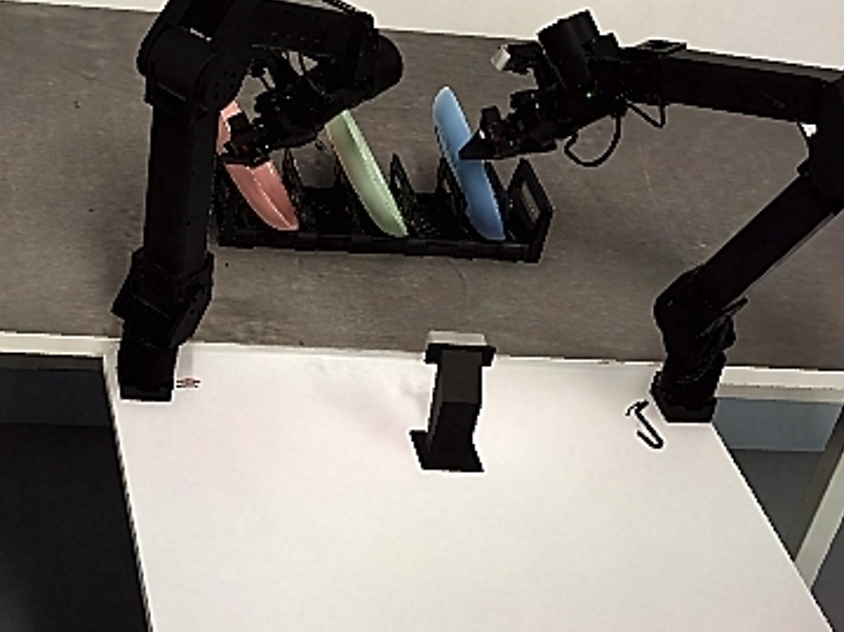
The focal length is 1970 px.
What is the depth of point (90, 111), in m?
2.516
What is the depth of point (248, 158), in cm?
212.5
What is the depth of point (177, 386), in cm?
205.1
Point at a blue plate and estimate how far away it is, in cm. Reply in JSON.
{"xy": [445, 116], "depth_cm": 230.0}
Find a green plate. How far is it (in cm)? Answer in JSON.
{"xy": [358, 165], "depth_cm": 224.4}
